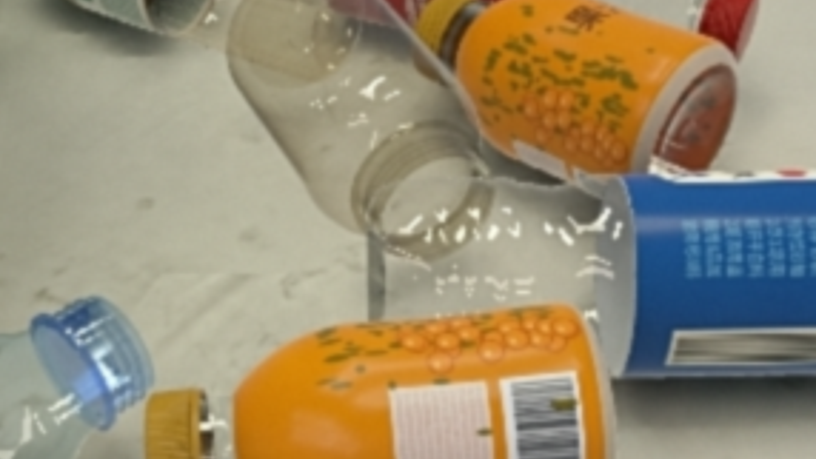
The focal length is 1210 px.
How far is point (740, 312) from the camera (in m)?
0.347
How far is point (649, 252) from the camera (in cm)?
34.5
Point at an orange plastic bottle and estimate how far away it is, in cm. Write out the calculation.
Position in the image: (403, 403)
Edges: (203, 453), (616, 419)
Apparent size = √((616 − 203)² + (453 − 419)²) = 414 px
Physical size ≈ 10.4 cm
Depth = focal length × physical size ÷ apparent size = 1210 × 10.4 ÷ 414 = 30.4 cm
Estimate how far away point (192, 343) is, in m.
0.408
